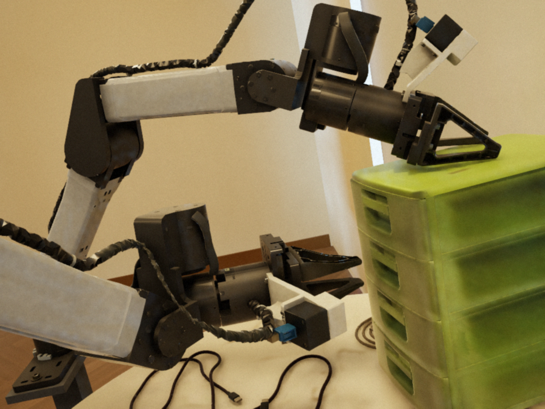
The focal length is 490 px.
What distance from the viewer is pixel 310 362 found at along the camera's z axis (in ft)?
2.19

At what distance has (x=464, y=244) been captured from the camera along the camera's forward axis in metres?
0.45

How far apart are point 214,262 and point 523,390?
33.9 cm

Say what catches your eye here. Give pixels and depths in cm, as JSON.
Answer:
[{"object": "long black cable", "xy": [233, 394], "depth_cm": 61.5}]

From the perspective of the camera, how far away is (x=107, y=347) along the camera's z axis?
37.2 cm

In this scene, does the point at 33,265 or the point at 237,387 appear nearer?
the point at 33,265

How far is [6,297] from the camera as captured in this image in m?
0.31

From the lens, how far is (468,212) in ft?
1.47

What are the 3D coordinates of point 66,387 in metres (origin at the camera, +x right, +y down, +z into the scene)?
(-0.297, 0.265, 0.714)

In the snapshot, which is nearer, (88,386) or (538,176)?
(538,176)

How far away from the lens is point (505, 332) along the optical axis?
48.3cm

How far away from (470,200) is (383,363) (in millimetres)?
256

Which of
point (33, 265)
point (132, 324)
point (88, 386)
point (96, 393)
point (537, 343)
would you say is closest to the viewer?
point (33, 265)

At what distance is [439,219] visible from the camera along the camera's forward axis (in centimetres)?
44.3

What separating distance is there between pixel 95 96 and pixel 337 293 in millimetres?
375

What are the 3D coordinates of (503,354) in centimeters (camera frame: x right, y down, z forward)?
(22.8, 14.8, 48.6)

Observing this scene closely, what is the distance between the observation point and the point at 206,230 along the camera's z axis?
1.541 ft

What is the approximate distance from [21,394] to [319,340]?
1.694 ft
